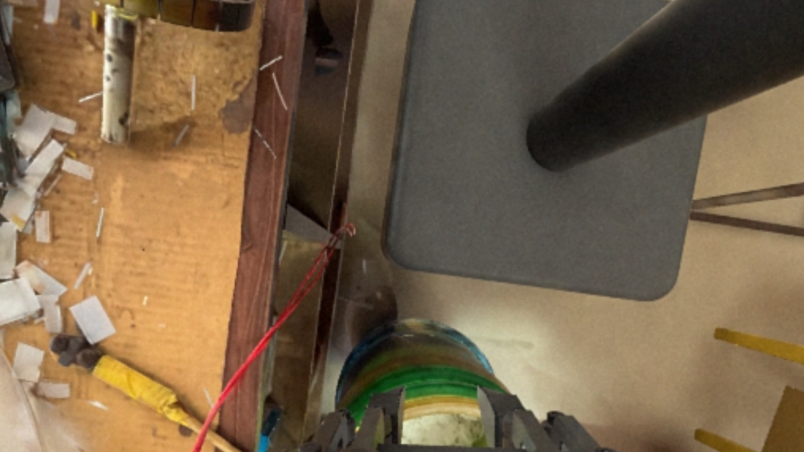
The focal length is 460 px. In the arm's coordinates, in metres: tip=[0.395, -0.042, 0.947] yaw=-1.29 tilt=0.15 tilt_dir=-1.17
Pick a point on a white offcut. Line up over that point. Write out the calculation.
White offcut: at (94, 322)
Going straight down, the gripper lands at: (375, 283)
Error right in the image ≈ -0.220 m
Error up in the image ≈ 0.028 m (measured in the arm's xy plane; from this camera angle, the point appears below the landing spot)
Image right, in the arm's axes = (cos(yaw), sin(yaw)) = (cos(-1.29), sin(-1.29)) = (0.277, -0.961)
Image up, in the arm's axes = (-sin(yaw), cos(yaw)) = (0.961, 0.277)
Move = error right · image right + error up · image up = -0.220 · (0.277, -0.961) + 0.028 · (0.961, 0.277) = (-0.034, 0.219) m
Target = tip + move = (0.395, -0.042) + (-0.034, 0.219) = (0.361, 0.177) m
Distance to move = √((-0.034)² + 0.219²) = 0.222 m
Lined up to begin with (within 0.02 m)? 0.222 ≥ 0.02, so no
